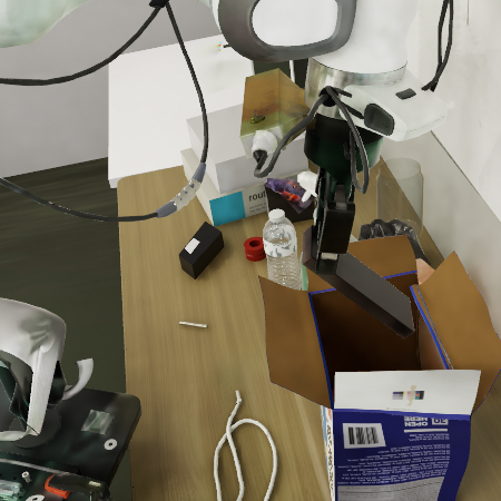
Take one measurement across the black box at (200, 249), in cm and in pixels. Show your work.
Actual size ≈ 6.4 cm
Opposite edges: (189, 240), (212, 259)
Size in the image = √((212 − 189)² + (259 − 240)²) = 30 px
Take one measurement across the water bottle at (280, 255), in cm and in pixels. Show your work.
Actual size ≈ 5.8 cm
Opposite edges: (266, 257), (297, 253)
Size in the image = √((297 − 266)² + (257 − 253)²) = 31 px
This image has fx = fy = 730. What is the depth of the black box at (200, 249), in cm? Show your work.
Distance = focal length × actual size / size in the image = 730 × 6.4 / 30 = 155.7 cm
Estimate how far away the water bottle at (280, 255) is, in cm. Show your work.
Distance = focal length × actual size / size in the image = 730 × 5.8 / 31 = 136.6 cm
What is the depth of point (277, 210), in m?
1.343
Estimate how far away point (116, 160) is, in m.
1.992
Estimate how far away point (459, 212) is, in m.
1.313
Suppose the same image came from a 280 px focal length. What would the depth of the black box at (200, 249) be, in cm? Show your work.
Distance = focal length × actual size / size in the image = 280 × 6.4 / 30 = 59.7 cm
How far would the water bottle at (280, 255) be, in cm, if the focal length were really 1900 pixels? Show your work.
Distance = focal length × actual size / size in the image = 1900 × 5.8 / 31 = 355.5 cm
